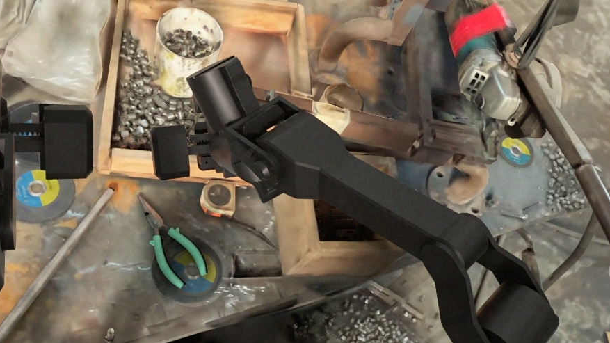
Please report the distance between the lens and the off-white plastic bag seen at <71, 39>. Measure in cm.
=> 91.1 centimeters
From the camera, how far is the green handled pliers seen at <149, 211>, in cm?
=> 88.6 centimeters
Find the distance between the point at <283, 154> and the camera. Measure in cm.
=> 57.9 centimeters
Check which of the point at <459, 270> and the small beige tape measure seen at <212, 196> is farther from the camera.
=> the small beige tape measure seen at <212, 196>
